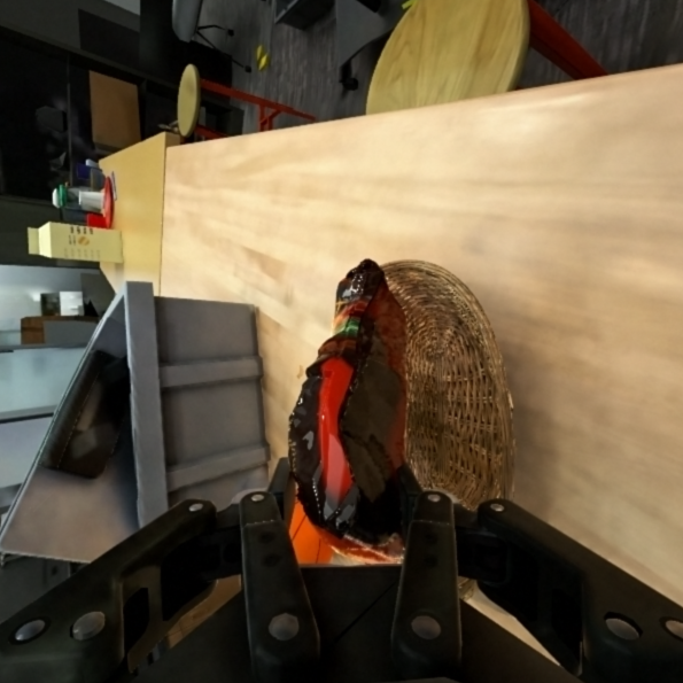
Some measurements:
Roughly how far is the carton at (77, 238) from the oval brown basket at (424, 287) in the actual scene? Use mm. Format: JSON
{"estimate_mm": 1574}
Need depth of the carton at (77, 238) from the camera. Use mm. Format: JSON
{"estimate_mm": 1355}
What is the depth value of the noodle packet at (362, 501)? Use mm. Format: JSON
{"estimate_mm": 125}
